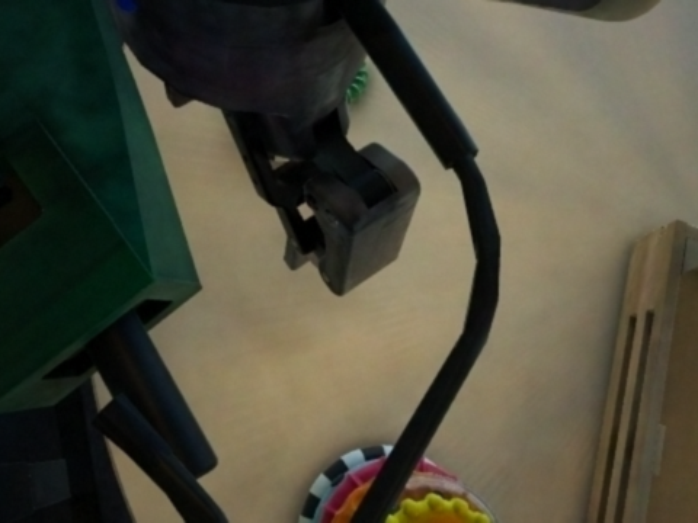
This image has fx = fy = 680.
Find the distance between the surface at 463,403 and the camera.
Looks like 460 millimeters.
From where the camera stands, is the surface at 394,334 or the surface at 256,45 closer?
The surface at 256,45 is nearer.
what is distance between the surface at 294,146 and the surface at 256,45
Approximately 50 millimeters.
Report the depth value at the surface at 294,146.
Its depth is about 200 millimeters.
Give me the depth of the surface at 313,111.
Roughly 188 millimeters.
